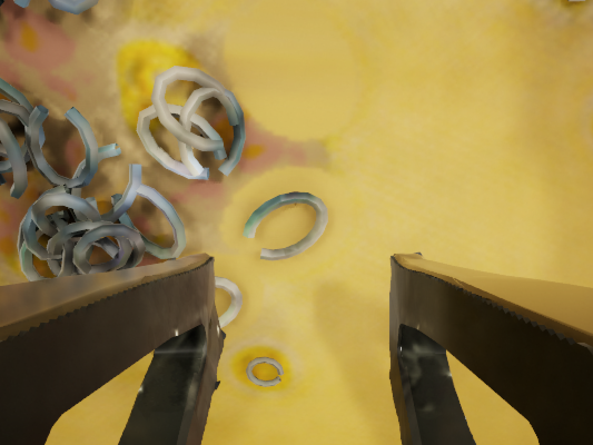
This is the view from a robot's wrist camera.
Need depth of the open metal ring at (269,208) from the camera. Say it as you would aloud.
=> twelve centimetres
How far are the open metal ring at (269,208) and pixel (482,146) from each other? Say it as you would aloud.
=> five centimetres
checking depth order, pixel (417,157) or pixel (358,388) nearer the camera?
=> pixel (417,157)
What's the depth of pixel (563,141) in this frame? Say it as you would aloud.
=> twelve centimetres
Say the depth of pixel (223,363). Say it as you would aloud.
=> fourteen centimetres
the camera and pixel (482,146) more than 29 centimetres apart?
=> nope
does the camera sit more than 7 centimetres from pixel (319,79)
=> yep
